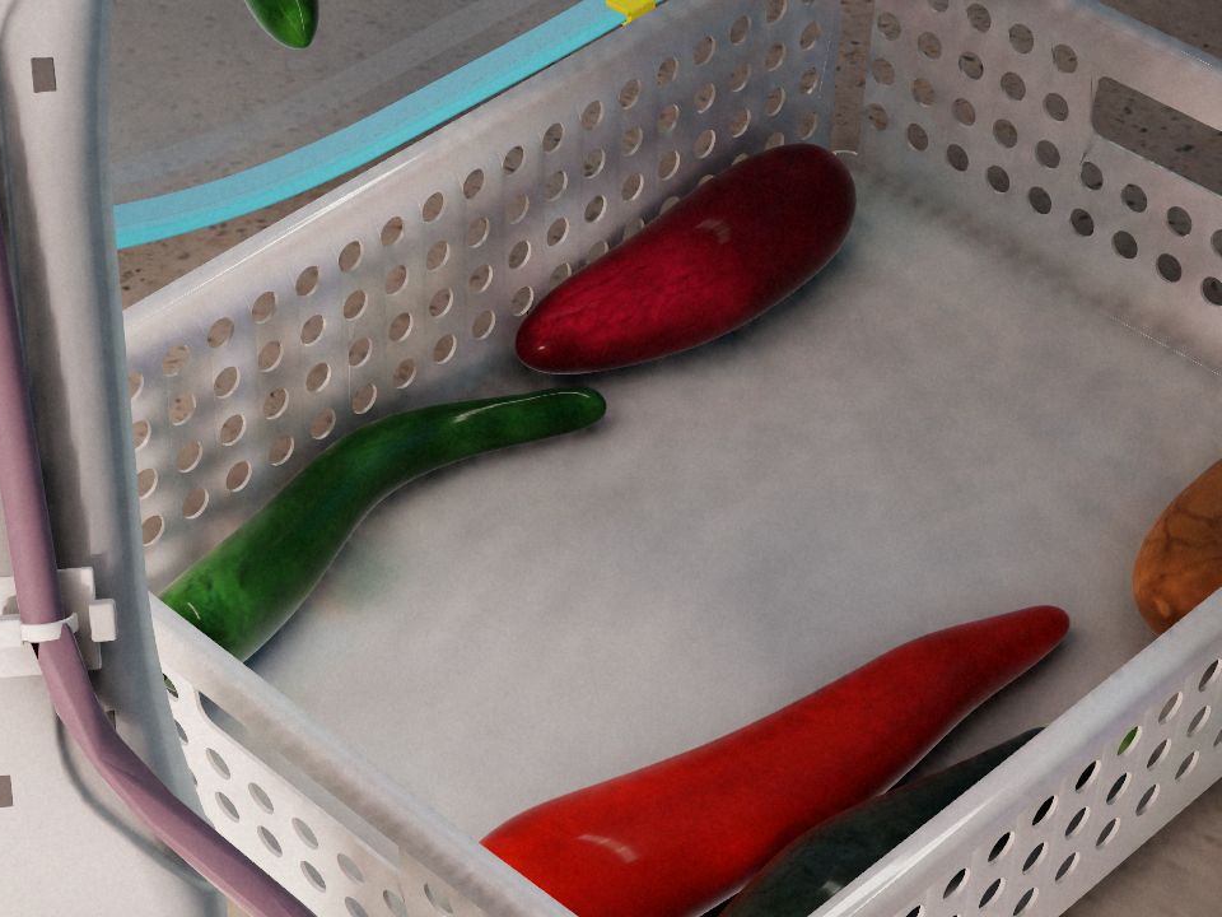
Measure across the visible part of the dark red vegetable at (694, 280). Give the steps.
True size ~ 3.7 cm
Edge pixels: (653, 219), (729, 332)
Size in the image = sqrt((729 - 653)**2 + (332 - 219)**2) = 136 px
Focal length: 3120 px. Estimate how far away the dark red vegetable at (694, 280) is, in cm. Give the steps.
Distance from the camera = focal length * true size / size in the image = 3120 * 3.7 / 136 = 84.9 cm
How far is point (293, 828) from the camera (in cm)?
68.9
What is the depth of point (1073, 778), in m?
0.66
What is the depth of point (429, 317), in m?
0.83
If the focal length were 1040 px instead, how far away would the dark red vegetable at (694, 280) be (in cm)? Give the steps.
Distance from the camera = focal length * true size / size in the image = 1040 * 3.7 / 136 = 28.3 cm
